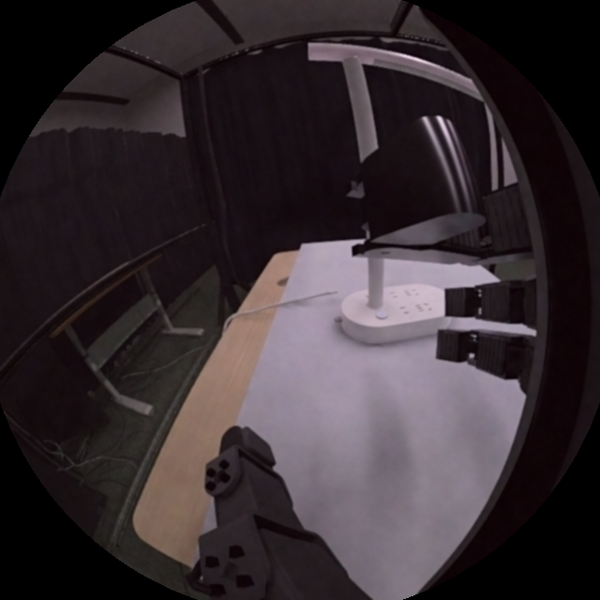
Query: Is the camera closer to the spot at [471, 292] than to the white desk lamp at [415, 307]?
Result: Yes.
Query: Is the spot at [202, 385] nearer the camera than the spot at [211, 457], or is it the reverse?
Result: The spot at [211, 457], by the look of it.
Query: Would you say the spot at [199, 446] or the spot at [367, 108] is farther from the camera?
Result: My answer is the spot at [199, 446].
